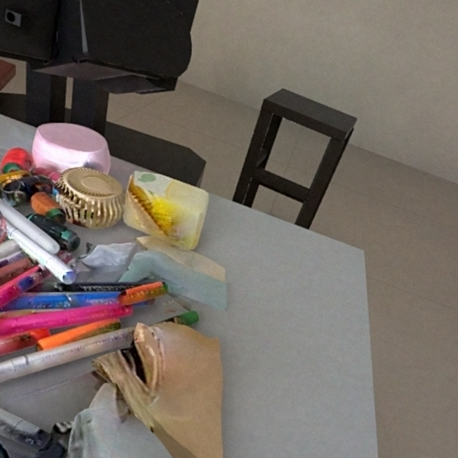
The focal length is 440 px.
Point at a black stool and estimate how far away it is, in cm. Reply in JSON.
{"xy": [285, 105], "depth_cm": 107.4}
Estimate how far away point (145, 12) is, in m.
0.472
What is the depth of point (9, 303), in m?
0.370
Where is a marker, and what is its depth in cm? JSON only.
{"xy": [50, 243], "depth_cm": 41.7}
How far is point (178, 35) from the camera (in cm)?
51.8
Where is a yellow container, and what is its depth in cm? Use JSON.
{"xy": [150, 205], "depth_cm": 51.1}
